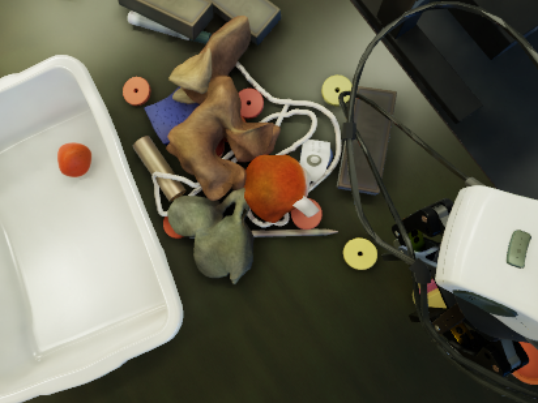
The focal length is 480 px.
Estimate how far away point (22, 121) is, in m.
0.650
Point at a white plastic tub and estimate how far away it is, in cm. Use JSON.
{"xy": [98, 290], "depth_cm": 63.8}
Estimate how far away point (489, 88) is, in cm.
126.6
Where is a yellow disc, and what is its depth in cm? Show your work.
Position in the image: (350, 247)
Opposite edges: (343, 253), (377, 253)
Span in pixels = 377 - 343 = 34 px
Actual span: about 4.0 cm
Depth = focal length * actual span / span in pixels = 480 * 4.0 / 34 = 56.5 cm
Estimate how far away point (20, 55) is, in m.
0.699
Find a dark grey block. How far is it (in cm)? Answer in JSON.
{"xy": [183, 4], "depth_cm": 62.0}
